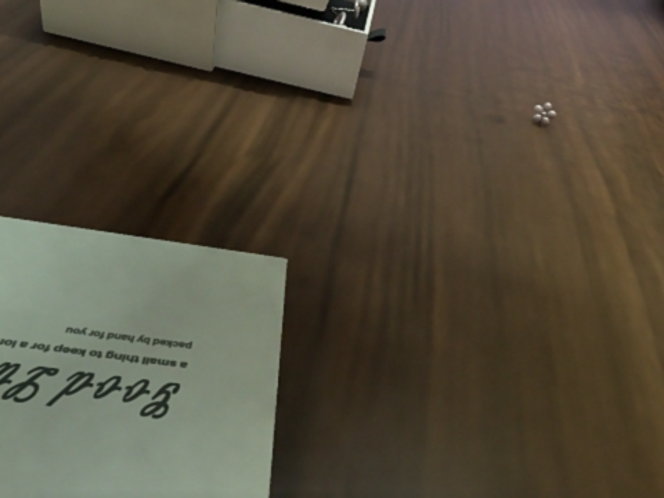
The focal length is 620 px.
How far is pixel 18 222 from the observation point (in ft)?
0.437

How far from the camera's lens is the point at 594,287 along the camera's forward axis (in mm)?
214

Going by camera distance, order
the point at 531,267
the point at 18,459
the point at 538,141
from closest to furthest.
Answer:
the point at 18,459
the point at 531,267
the point at 538,141

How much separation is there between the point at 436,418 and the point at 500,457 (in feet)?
0.058

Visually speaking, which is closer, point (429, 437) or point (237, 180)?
point (429, 437)

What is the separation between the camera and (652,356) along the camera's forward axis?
0.194 meters

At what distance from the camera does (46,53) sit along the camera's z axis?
0.851 ft

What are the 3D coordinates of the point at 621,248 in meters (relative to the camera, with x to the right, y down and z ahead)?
(0.109, 0.000, 0.235)

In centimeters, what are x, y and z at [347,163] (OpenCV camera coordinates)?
(0.6, -3.3, 24.1)

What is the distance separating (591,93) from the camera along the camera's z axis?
34.3 cm

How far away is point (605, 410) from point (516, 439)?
3.2 cm

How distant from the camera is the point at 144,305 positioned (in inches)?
4.84

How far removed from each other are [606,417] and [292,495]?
3.62 inches

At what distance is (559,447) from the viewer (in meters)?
0.161

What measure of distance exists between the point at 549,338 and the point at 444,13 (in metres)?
0.271

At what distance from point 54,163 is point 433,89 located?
184 millimetres

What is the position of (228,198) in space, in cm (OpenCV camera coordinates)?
(-3.5, -1.7, 21.0)

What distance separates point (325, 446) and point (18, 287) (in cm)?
7.7

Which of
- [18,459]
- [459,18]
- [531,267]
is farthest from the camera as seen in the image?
[459,18]

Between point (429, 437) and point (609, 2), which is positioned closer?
point (429, 437)

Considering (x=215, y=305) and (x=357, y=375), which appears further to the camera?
(x=357, y=375)

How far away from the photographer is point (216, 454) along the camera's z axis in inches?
4.03

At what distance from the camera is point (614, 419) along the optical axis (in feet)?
0.564
